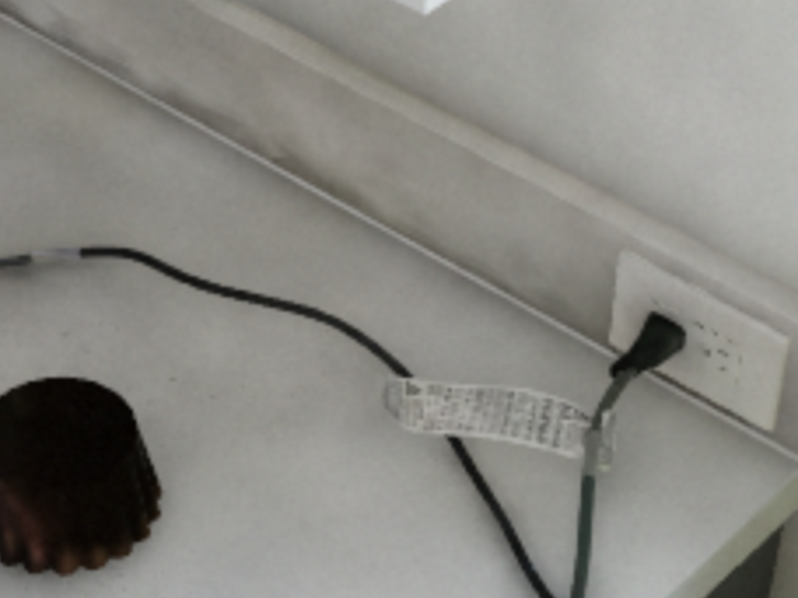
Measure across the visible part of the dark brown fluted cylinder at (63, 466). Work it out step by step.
Physical size ≈ 12.1 cm
Edges: (63, 377), (63, 577)
Size in pixels = 577 - 377 = 200 px
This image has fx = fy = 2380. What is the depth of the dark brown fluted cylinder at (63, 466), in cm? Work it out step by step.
Distance from the camera = focal length * physical size / size in pixels = 2380 * 12.1 / 200 = 144.0 cm
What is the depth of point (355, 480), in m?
1.442
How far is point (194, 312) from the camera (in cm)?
154.9
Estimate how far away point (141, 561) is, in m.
1.399
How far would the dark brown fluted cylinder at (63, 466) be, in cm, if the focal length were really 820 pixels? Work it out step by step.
Distance from the camera = focal length * physical size / size in pixels = 820 * 12.1 / 200 = 49.6 cm
